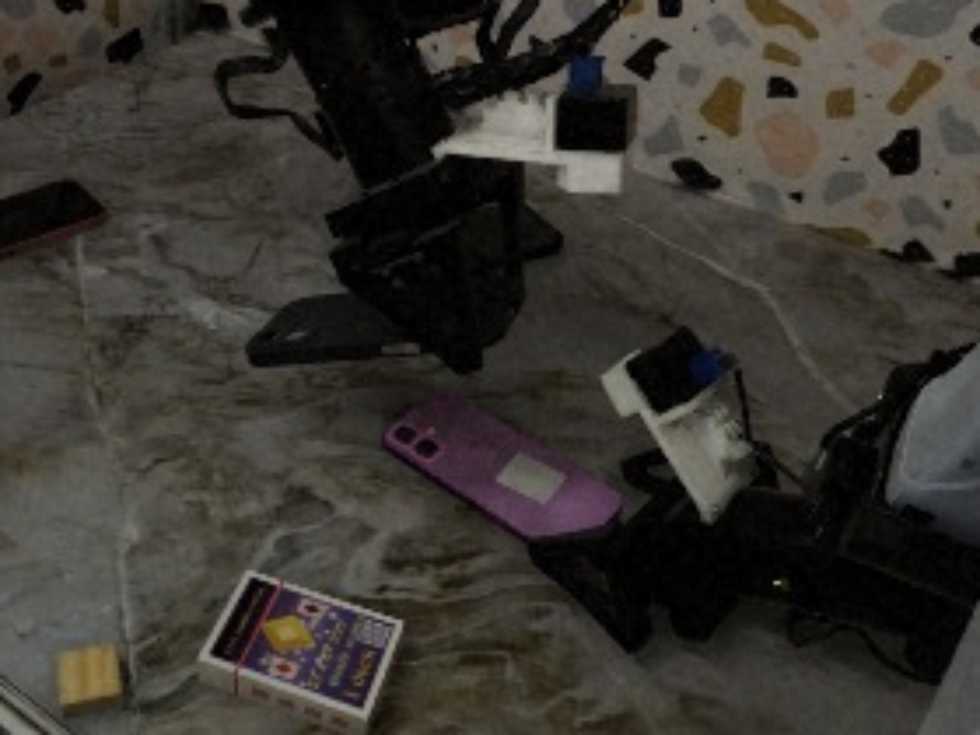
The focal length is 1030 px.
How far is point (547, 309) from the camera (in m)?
0.799
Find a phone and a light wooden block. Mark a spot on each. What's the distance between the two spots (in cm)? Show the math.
Phone: at (435, 428), depth: about 67.4 cm
Light wooden block: at (89, 666), depth: about 51.5 cm
Offset in the image plane: about 21.1 cm
Depth offset = 67.4 - 51.5 = 15.9 cm
Straight-line distance = sqrt(offset in the image plane^2 + depth offset^2) = sqrt(21.1^2 + 15.9^2) = 26.4 cm
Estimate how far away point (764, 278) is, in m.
0.852
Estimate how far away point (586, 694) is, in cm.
53.1
